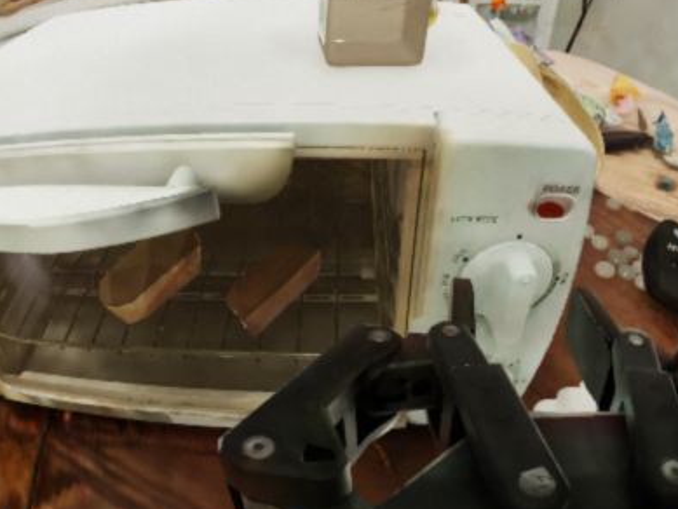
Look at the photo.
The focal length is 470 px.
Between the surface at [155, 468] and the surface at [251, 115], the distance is 225 millimetres.
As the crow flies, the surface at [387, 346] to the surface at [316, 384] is 24 millimetres.
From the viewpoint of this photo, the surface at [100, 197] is 131 millimetres away.
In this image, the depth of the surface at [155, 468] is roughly 258 millimetres.
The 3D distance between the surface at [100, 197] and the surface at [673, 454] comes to 157 millimetres.
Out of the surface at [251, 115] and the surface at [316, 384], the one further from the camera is the surface at [251, 115].
